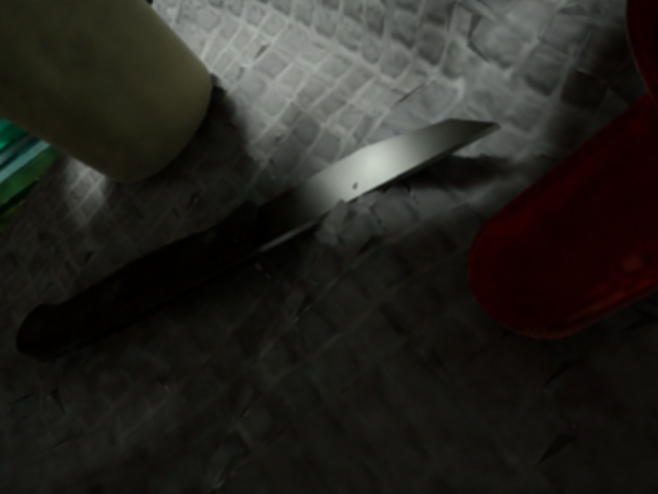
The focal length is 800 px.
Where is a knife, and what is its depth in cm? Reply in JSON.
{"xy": [399, 157], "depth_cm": 21.1}
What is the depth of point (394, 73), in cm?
24.4
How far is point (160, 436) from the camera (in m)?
0.23
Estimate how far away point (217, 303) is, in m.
0.25
